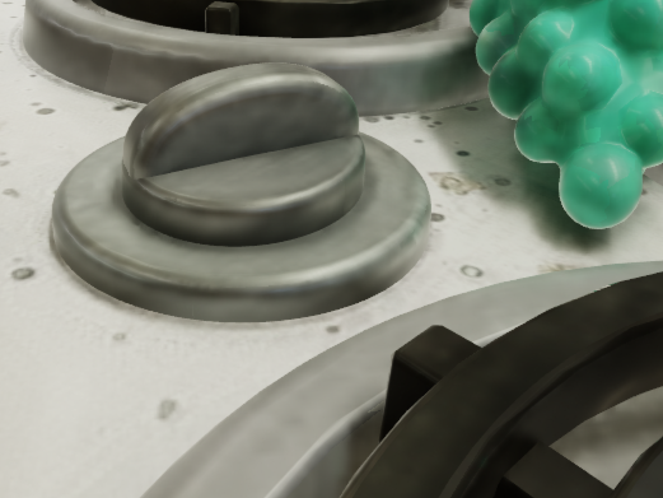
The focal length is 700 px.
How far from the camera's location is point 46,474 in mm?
60

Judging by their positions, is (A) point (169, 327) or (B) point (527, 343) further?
(A) point (169, 327)

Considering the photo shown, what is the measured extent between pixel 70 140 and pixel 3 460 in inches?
2.85

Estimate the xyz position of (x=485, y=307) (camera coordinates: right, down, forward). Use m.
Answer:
(0.014, 0.005, 0.066)

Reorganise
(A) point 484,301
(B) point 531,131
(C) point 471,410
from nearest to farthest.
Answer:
(C) point 471,410
(A) point 484,301
(B) point 531,131

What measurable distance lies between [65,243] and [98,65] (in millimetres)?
66

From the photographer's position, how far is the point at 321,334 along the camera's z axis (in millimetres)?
80

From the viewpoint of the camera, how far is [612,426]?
6.2cm

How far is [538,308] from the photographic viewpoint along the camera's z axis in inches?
2.61

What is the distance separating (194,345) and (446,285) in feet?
0.108

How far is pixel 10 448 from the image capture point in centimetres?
6.2

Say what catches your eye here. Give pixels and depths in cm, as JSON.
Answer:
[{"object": "hob knob", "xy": [250, 176], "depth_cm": 8.8}]

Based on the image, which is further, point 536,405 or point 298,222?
point 298,222

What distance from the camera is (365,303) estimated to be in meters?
0.085

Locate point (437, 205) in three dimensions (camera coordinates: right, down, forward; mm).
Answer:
(16, -6, 108)

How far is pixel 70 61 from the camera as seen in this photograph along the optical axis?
0.471 ft

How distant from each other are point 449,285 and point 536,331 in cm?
4.0

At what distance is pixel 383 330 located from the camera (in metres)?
0.062
